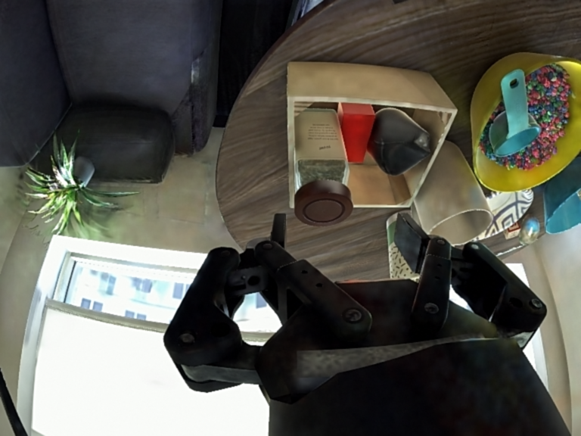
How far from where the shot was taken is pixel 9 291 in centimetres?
65.2

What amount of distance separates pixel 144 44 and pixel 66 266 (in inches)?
38.65

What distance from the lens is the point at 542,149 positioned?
0.713ft

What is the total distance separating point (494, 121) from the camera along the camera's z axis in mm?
203

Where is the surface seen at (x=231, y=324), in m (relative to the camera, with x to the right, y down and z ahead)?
(-0.018, 0.033, 0.077)

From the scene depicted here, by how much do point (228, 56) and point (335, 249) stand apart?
1089mm

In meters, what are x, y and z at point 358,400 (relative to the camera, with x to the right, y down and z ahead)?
(0.011, 0.031, 0.038)

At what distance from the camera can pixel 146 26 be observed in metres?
0.621

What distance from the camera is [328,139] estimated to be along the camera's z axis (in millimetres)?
214

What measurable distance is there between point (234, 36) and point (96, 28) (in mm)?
622

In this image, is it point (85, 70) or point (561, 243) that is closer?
point (85, 70)

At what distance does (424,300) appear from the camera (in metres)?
0.077

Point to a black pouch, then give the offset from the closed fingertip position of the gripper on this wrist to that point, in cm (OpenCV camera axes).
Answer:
[401, 149], offset (6.5, -6.2, 4.7)

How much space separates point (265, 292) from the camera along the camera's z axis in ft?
0.408

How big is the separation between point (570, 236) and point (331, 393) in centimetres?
204.7

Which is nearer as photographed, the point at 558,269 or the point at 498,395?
the point at 498,395

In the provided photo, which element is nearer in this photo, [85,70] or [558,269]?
[85,70]

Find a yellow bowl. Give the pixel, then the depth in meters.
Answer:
[511,182], 0.241 meters

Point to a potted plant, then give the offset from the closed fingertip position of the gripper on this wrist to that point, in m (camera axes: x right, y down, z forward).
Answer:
(72, 181), offset (-0.760, -0.124, 0.517)

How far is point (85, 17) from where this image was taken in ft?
1.727
